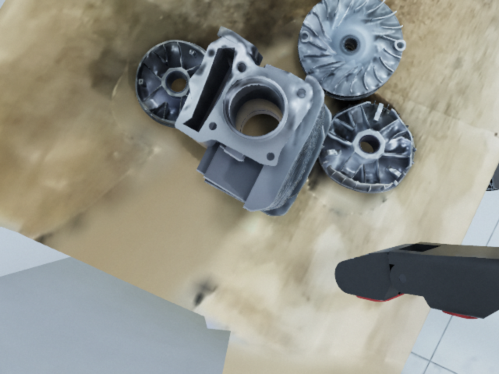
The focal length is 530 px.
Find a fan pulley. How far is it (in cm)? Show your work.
Location: (387, 47)
Edges: (297, 47), (405, 47)
Apparent size = 405 - 297 = 108 px
Real size ≈ 12.7 cm
Distance = focal length * real size / apparent size = 530 * 12.7 / 108 = 62.3 cm
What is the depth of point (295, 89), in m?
0.496
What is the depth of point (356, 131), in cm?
66.7
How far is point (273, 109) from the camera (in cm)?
61.3
